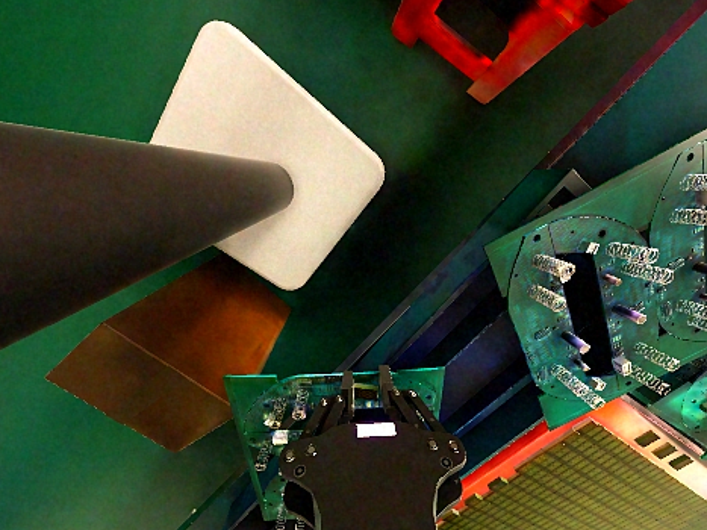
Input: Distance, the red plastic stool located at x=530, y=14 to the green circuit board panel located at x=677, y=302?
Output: 603 millimeters
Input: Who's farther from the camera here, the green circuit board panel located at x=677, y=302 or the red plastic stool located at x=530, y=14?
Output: the red plastic stool
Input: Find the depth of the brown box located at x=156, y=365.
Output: 554 millimeters
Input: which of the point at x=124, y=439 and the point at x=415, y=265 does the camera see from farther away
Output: the point at x=124, y=439
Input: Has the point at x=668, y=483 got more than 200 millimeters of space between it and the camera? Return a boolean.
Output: true
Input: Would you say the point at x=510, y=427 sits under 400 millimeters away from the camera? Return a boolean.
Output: true
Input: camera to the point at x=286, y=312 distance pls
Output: 1013 millimeters
